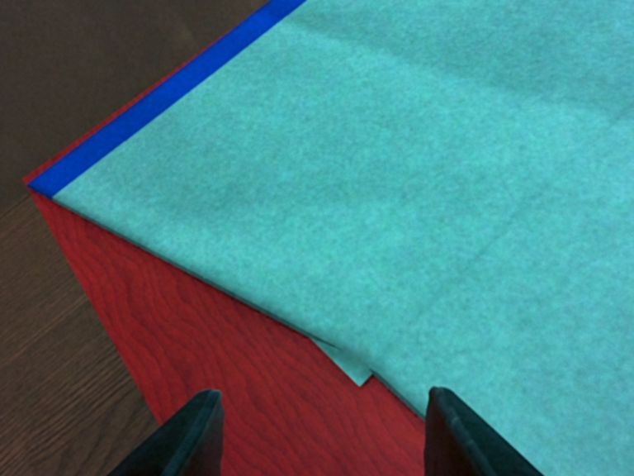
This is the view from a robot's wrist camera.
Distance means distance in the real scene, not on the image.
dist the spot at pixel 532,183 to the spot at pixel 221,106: 175 mm
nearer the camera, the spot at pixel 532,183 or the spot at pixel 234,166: the spot at pixel 532,183
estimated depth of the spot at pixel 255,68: 309 mm
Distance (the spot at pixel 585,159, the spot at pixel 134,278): 204 mm
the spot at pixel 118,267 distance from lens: 253 mm
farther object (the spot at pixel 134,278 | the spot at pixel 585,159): the spot at pixel 134,278
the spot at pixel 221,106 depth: 297 mm
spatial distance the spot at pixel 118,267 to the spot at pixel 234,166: 75 mm
